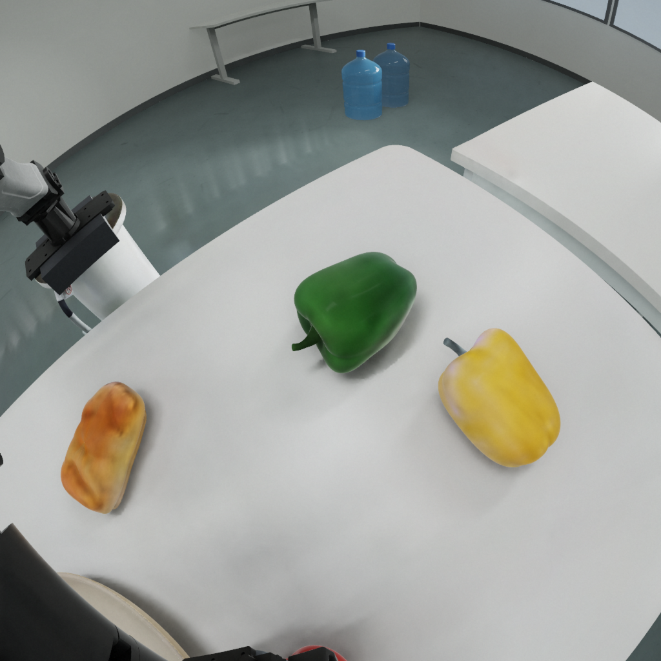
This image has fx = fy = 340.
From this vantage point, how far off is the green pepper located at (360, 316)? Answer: Roughly 212 millimetres
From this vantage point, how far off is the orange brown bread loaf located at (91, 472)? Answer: Roughly 194 millimetres
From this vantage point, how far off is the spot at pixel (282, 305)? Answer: Roughly 296 millimetres
